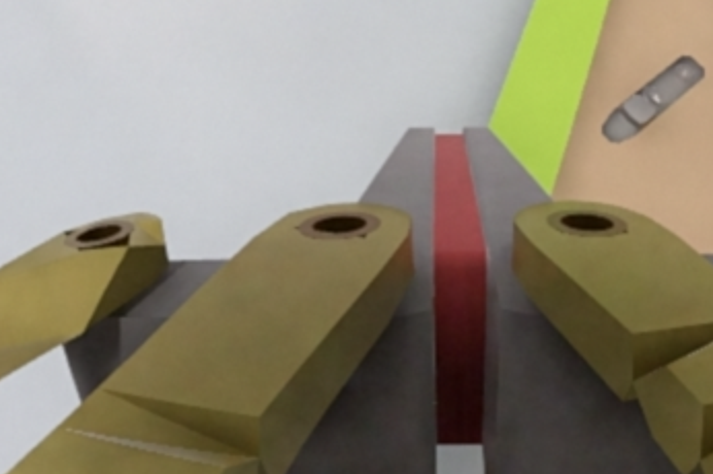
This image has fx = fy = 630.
pixel 99,180 offset from gripper (L/R) = left: 0.098 meters
axial distance tip to pixel 99,180 = 0.053 meters
